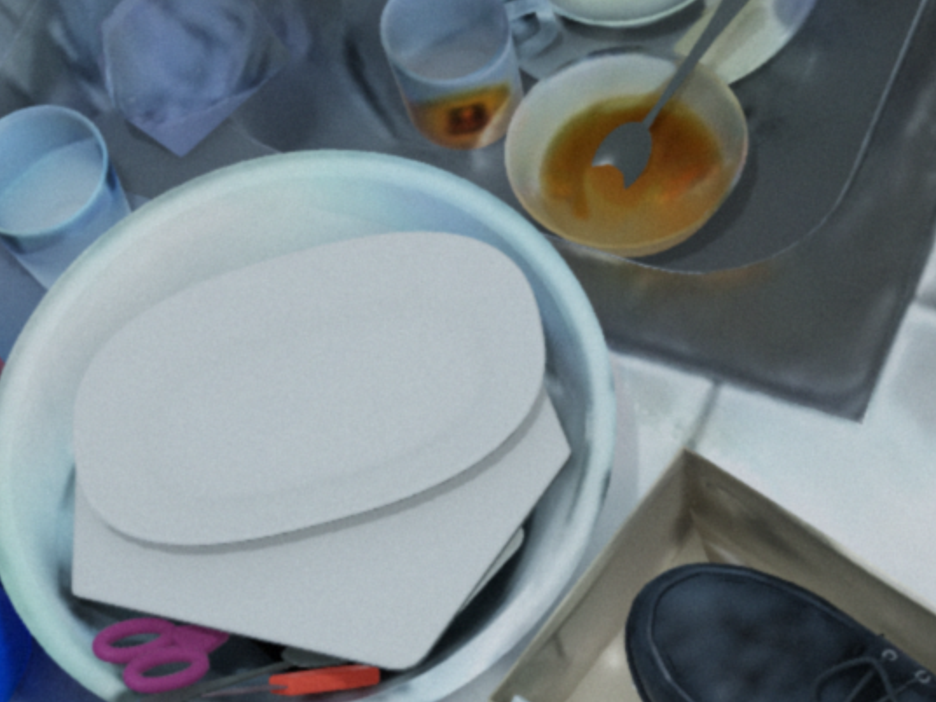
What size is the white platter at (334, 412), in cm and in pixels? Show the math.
Real size ≈ 24.4 cm
Edge pixels: (73, 447), (542, 329)
Size in pixels = √((542 − 73)² + (447 − 329)²) = 484 px
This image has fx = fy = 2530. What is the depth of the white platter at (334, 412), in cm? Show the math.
Distance from the camera = focal length × real size ÷ size in pixels = 2530 × 24.4 ÷ 484 = 127.5 cm
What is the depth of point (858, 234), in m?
1.356
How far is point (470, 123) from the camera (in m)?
1.558
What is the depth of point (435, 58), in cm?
161.0
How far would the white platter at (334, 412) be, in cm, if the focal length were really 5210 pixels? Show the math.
Distance from the camera = focal length × real size ÷ size in pixels = 5210 × 24.4 ÷ 484 = 262.7 cm
